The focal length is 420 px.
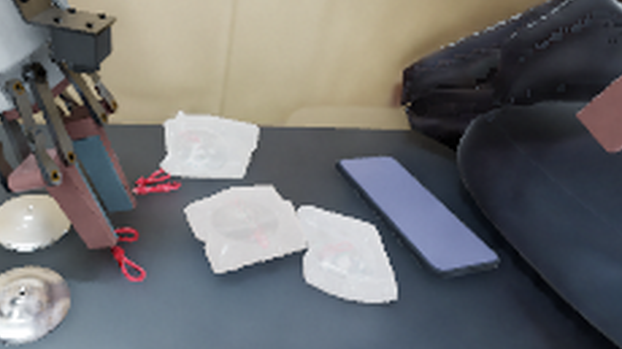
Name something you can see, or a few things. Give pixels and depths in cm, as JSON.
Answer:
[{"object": "silver disc", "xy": [17, 312], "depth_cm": 19.0}, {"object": "phone", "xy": [379, 177], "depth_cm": 42.5}, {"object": "translucent bag", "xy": [344, 255], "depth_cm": 29.4}]

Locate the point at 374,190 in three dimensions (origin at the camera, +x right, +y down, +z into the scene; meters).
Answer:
(0.043, 0.017, 0.403)

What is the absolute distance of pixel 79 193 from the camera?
21.0cm

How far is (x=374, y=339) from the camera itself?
0.911 feet

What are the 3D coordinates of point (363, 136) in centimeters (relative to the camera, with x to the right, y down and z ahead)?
(4.2, -4.0, 50.3)

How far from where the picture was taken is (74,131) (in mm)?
235

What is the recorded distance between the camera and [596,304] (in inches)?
12.78

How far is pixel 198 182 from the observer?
1.133 feet

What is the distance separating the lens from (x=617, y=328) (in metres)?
0.32

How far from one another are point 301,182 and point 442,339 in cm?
16.7

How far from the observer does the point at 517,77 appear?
41.9 centimetres

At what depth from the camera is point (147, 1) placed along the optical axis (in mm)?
329
